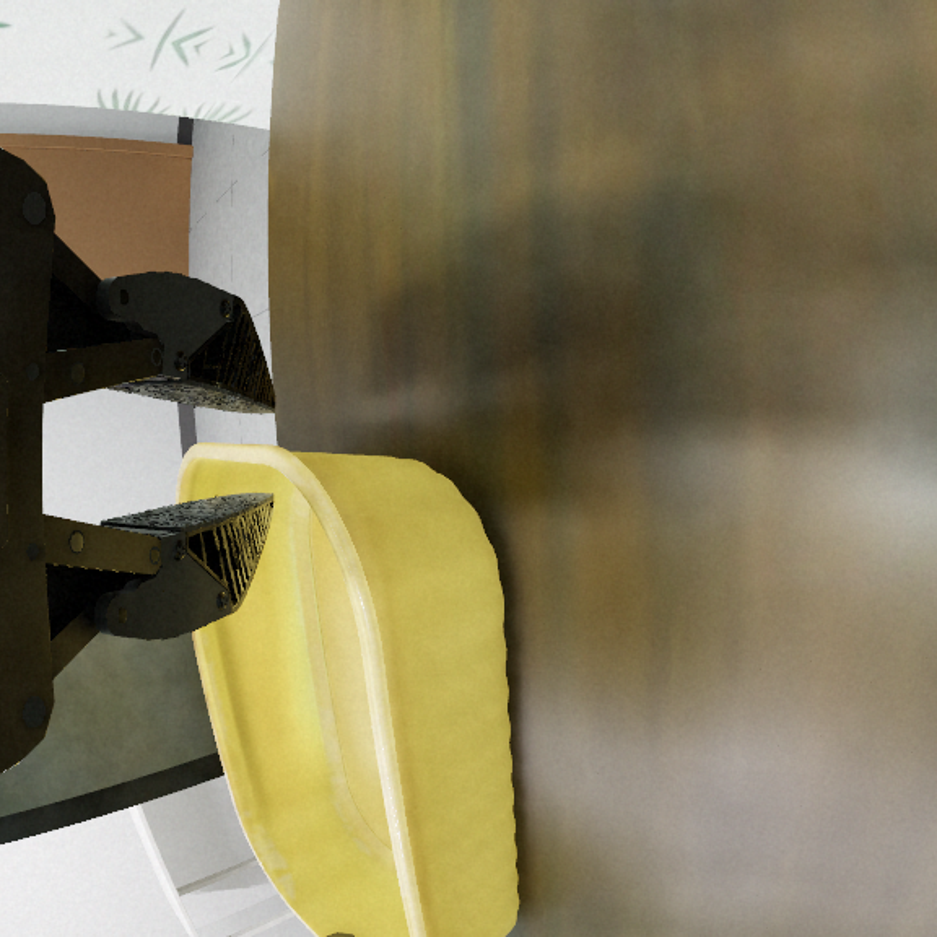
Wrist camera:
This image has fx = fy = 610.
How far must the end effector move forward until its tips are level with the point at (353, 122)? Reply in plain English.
The point at (353, 122) is 0.04 metres ahead.
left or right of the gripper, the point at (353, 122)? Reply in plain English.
I'd say right.
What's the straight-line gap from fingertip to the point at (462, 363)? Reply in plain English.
It's 0.07 metres.
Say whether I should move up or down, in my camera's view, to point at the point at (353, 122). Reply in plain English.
Up, in the image.
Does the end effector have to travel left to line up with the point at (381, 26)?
No.
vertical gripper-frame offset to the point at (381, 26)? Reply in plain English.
Go 0.19 metres up.
